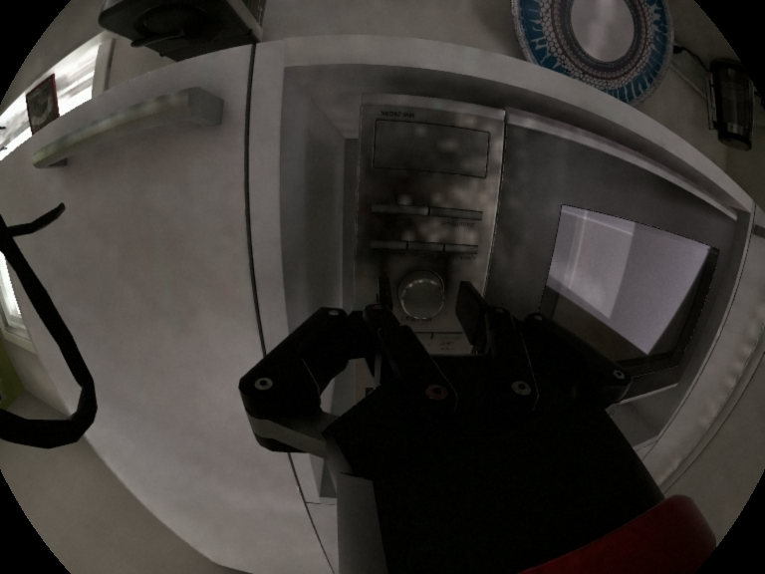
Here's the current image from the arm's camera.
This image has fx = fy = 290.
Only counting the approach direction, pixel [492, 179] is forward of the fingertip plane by 1.5 cm.
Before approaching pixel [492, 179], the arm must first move 4.2 cm right and 6.7 cm up.
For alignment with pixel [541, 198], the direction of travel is right.
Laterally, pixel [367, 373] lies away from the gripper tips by 3.6 cm left.
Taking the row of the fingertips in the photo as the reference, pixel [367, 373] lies below it.
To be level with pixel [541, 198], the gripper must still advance 1.7 cm.
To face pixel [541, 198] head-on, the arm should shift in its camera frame up.
